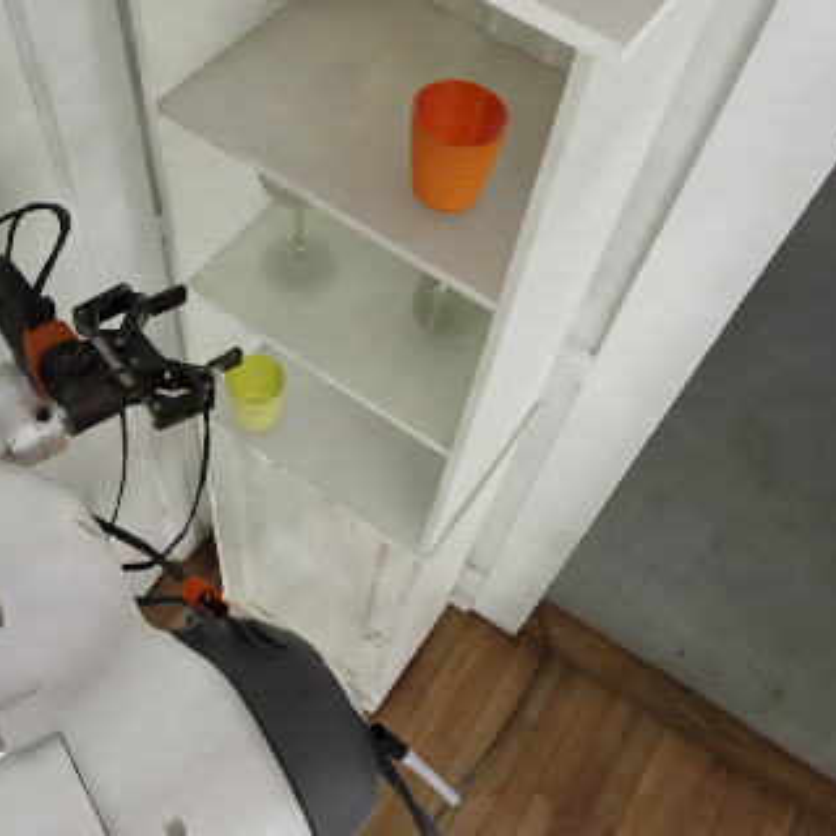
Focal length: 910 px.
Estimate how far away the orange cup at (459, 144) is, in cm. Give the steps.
Physical size ≈ 10.1 cm
Endpoints: (459, 81), (459, 211)
Size in the image = 211 − 81 = 130 px
Distance = focal length × physical size / size in the image = 910 × 10.1 / 130 = 70.7 cm
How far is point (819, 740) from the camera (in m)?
1.963
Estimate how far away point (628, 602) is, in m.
2.062
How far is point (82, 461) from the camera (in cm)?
136.8
